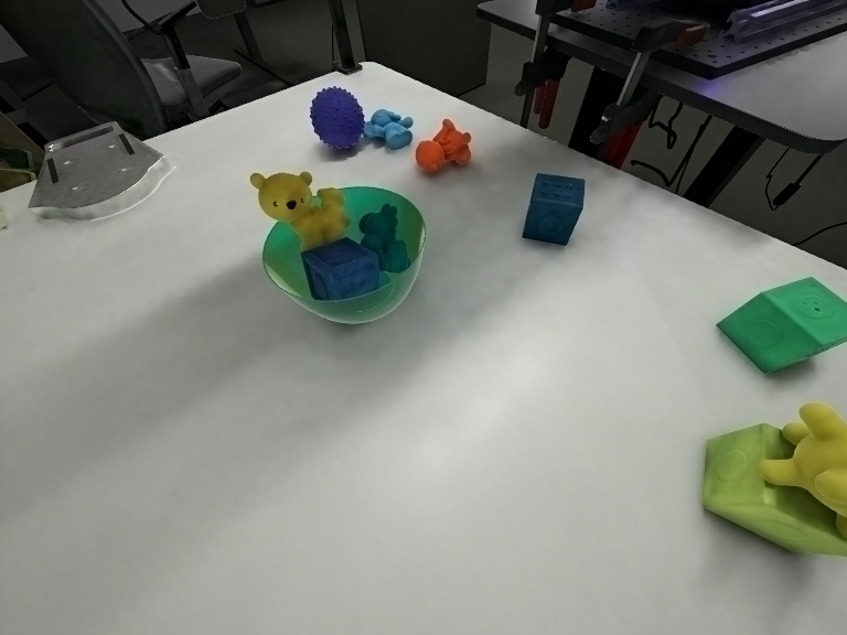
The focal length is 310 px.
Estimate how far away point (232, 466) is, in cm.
26.0
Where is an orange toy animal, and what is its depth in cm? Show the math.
Pixel: (442, 146)
Edge pixels: (424, 169), (462, 133)
Size in the image = √((462 − 424)² + (169 − 133)²) = 52 px
Physical size ≈ 7.8 cm
Depth = focal length × physical size / size in the image = 310 × 7.8 / 52 = 46.5 cm
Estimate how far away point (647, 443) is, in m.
0.252
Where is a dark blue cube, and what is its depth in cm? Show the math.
Pixel: (557, 226)
Edge pixels: (529, 203), (579, 214)
Size in the image = √((579 − 529)² + (214 − 203)²) = 51 px
Physical size ≈ 5.5 cm
Depth = focal length × physical size / size in the image = 310 × 5.5 / 51 = 33.4 cm
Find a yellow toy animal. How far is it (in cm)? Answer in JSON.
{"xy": [300, 215], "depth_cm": 28.9}
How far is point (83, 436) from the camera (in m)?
0.282
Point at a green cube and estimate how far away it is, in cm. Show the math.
Pixel: (780, 327)
Edge pixels: (772, 288), (798, 361)
Size in the image = √((798 − 772)² + (361 − 288)²) = 77 px
Physical size ≈ 6.5 cm
Depth = focal length × physical size / size in the image = 310 × 6.5 / 77 = 26.2 cm
